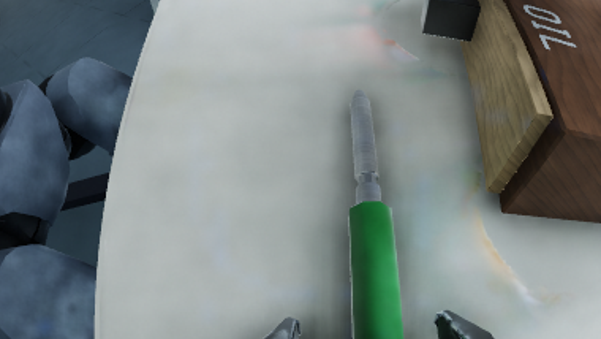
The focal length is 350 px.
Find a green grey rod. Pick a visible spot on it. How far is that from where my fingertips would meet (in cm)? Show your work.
Where the fingertips would meet: at (371, 320), depth: about 9.1 cm
Green grey rod: at (369, 257), depth: about 9.3 cm
Ahead = object depth - fingertip depth = 9.3 - 9.1 = 0.2 cm
Right of the fingertips: about -0.1 cm
Down from the fingertips: about -1.8 cm
Distance = sqrt(ahead^2 + right^2 + down^2) = sqrt(0.2^2 + (-0.1)^2 + (-1.8)^2) = 1.8 cm
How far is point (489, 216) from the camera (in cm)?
11.5
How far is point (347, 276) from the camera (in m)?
0.104
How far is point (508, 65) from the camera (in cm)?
10.3
